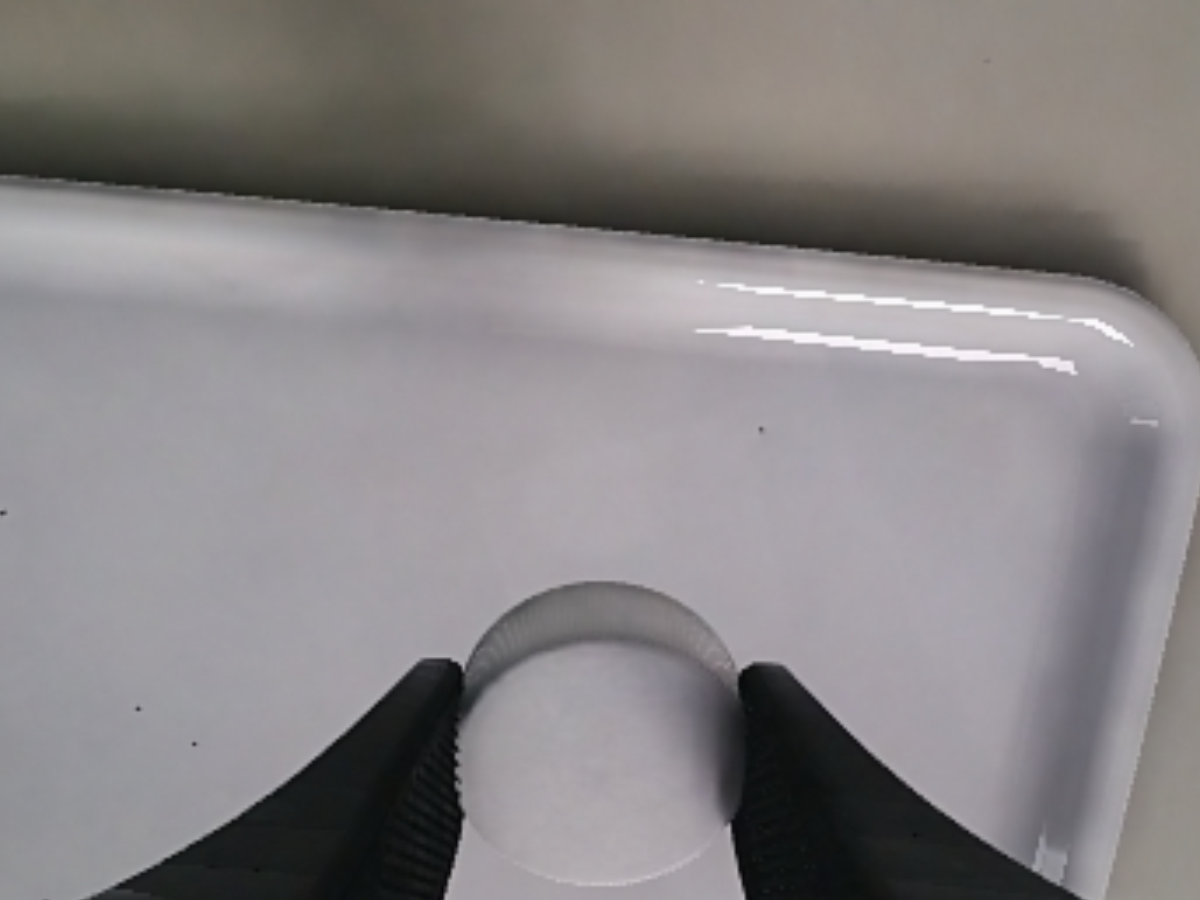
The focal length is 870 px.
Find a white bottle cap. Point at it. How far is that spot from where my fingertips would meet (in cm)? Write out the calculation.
Where the fingertips would meet: pixel (600, 723), depth ≈ 12.1 cm
White bottle cap: pixel (631, 754), depth ≈ 11.2 cm
Ahead = object depth − fingertip depth = 11.2 − 12.1 = -0.9 cm
Right of the fingertips ≈ 0.4 cm
Down from the fingertips ≈ 0.1 cm
Distance = √(ahead² + right² + down²) = √((-0.9)² + 0.4² + 0.1²) = 1.0 cm
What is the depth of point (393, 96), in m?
0.16
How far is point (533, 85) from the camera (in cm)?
16.0
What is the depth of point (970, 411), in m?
0.17
